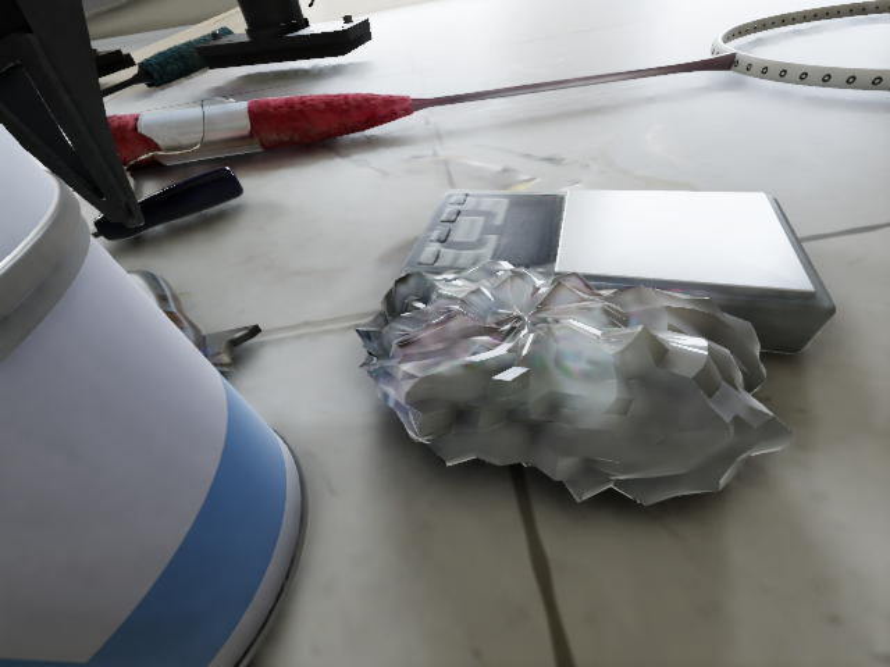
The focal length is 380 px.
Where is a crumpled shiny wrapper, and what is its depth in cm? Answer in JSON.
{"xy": [559, 375], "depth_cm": 7.3}
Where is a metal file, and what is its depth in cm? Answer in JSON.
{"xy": [225, 186], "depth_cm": 20.3}
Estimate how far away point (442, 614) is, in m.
0.07
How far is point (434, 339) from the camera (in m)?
0.08
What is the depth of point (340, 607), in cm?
7.6
